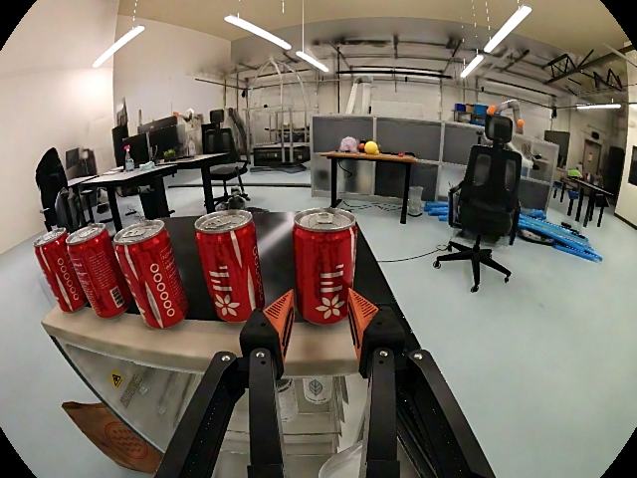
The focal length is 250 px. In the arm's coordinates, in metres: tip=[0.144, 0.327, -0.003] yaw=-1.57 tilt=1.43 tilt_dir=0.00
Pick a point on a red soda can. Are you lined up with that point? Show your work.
Red soda can: pixel (110, 280)
Going straight down, the gripper lands at: (320, 342)
Gap right in the picture ≈ -0.227 m
Gap up in the picture ≈ 0.016 m
Picture right, in the arm's axes = (cos(yaw), sin(yaw)) = (cos(-1.57), sin(-1.57)) = (0.001, -1.000)
Picture up, in the arm's axes = (-sin(yaw), cos(yaw)) = (1.000, 0.001)
Move = gap right × picture right + gap up × picture up = -0.227 × (0.001, -1.000) + 0.016 × (1.000, 0.001) = (0.016, 0.227) m
Target = tip + move = (0.144, 0.327) + (0.016, 0.227) = (0.160, 0.554) m
Length of the move = √(0.016² + 0.227²) = 0.228 m
Lined up (within 0.02 m)? 0.228 ≥ 0.02, so no
